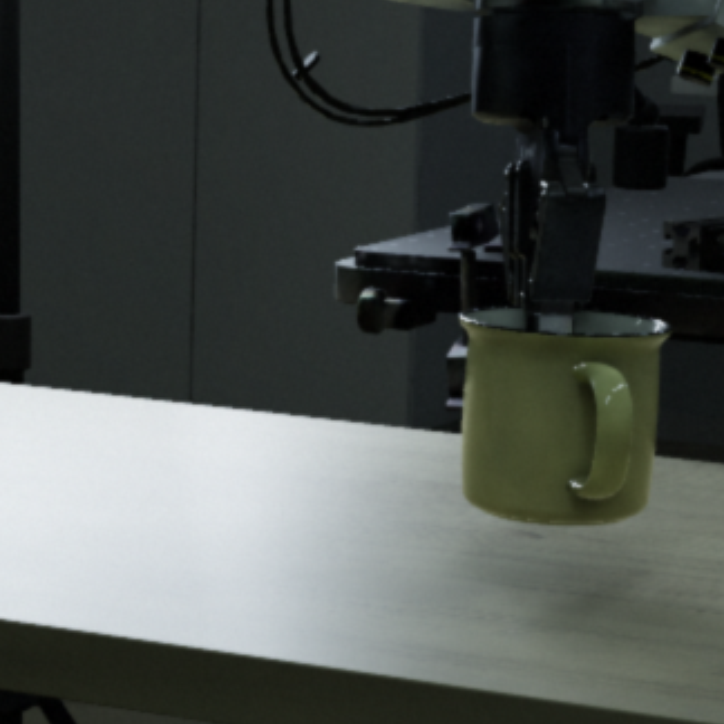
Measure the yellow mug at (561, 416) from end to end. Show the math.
Real size ≈ 8.6 cm
Edges: (463, 413), (656, 419)
Apparent size = √((656 − 463)² + (419 − 413)²) = 193 px
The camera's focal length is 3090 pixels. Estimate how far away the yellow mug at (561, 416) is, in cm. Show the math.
Distance from the camera = focal length × real size ÷ apparent size = 3090 × 8.6 ÷ 193 = 137.7 cm
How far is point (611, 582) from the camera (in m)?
1.396
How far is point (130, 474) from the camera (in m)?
1.605
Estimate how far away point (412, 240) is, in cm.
208.3
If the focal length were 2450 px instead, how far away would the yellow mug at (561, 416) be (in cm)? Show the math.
Distance from the camera = focal length × real size ÷ apparent size = 2450 × 8.6 ÷ 193 = 109.2 cm
